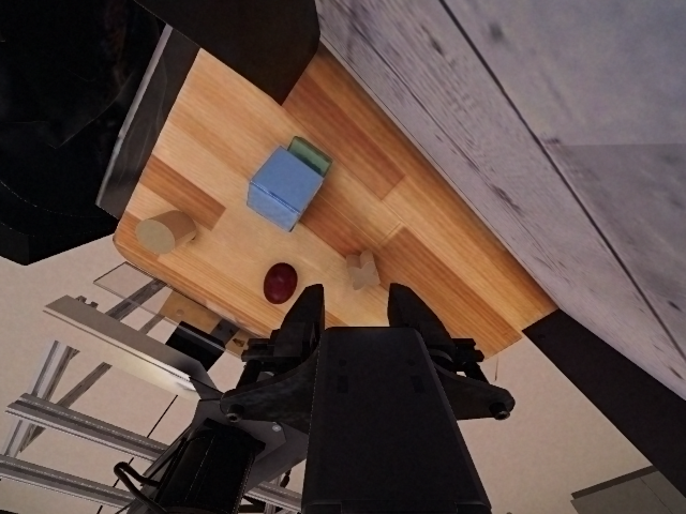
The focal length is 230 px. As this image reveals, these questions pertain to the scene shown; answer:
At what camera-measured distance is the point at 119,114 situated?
262 mm

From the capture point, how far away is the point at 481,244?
0.691 feet

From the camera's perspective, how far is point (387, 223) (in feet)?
0.661

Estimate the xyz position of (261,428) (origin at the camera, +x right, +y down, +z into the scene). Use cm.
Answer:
(-10.5, 22.1, 29.1)

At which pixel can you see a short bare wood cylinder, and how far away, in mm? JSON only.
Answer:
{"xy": [166, 240], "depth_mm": 176}

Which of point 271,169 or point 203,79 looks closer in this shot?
point 271,169

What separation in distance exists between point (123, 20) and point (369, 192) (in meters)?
0.299

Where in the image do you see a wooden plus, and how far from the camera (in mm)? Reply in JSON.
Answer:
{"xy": [362, 265], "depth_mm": 194}

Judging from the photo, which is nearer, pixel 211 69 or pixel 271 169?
pixel 271 169

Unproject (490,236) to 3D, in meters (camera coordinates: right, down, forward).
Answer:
(0.135, -0.019, 0.207)

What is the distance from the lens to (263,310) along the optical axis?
24.3cm

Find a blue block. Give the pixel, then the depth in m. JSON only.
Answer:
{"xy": [291, 194], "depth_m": 0.118}

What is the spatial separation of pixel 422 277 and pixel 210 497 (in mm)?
310

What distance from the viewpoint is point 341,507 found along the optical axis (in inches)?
1.29

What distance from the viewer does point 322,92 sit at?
160mm

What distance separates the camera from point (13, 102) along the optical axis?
0.601 feet

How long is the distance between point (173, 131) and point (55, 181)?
18.4 cm

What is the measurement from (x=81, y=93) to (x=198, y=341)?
11.10 inches

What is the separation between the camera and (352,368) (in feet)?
0.173

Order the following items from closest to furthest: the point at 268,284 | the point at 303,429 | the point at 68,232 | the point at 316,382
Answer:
the point at 316,382 → the point at 268,284 → the point at 68,232 → the point at 303,429

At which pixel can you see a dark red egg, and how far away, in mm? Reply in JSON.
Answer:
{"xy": [283, 289], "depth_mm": 214}
